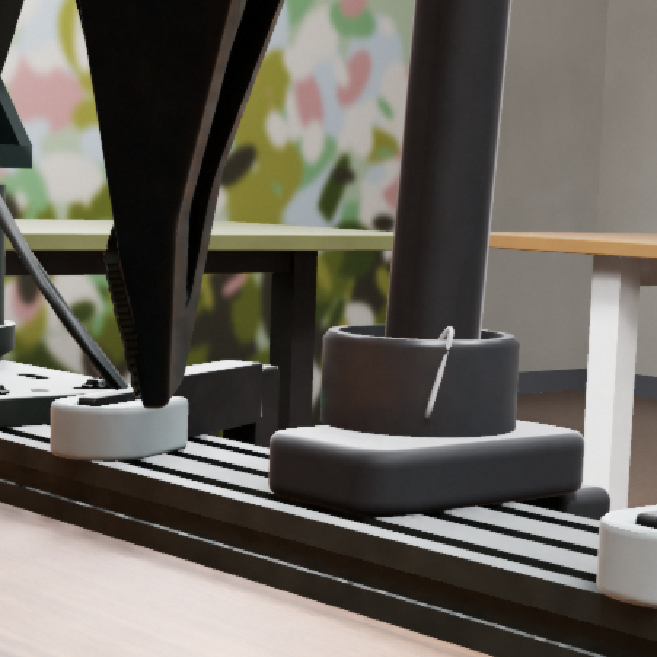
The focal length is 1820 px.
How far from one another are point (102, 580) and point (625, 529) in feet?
0.47

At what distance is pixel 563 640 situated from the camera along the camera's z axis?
1.204 feet

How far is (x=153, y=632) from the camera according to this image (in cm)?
38.7

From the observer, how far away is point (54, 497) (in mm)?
510

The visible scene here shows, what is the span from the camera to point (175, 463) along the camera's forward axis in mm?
497

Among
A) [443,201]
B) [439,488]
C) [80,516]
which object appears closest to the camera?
[439,488]

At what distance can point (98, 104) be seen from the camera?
0.760 ft

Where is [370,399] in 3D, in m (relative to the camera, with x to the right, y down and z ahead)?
(0.011, 0.018, 0.455)

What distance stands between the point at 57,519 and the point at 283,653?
151mm

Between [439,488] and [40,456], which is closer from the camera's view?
[439,488]

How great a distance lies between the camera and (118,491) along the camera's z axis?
1.592ft

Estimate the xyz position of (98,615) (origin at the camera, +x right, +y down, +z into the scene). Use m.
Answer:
(-0.051, 0.064, 0.401)

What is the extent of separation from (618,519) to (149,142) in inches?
6.14

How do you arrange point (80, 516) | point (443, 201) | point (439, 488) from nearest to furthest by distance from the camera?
point (439, 488) < point (443, 201) < point (80, 516)

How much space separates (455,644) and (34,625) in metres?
0.09

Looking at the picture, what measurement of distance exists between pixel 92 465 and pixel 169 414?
0.03 metres

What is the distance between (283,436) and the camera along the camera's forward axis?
44.8cm

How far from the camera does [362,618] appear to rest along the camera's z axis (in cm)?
40.8

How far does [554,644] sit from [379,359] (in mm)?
108

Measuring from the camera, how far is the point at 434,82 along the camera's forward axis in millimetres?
466

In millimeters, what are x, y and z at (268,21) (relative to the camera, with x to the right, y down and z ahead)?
(-9, -45, 269)
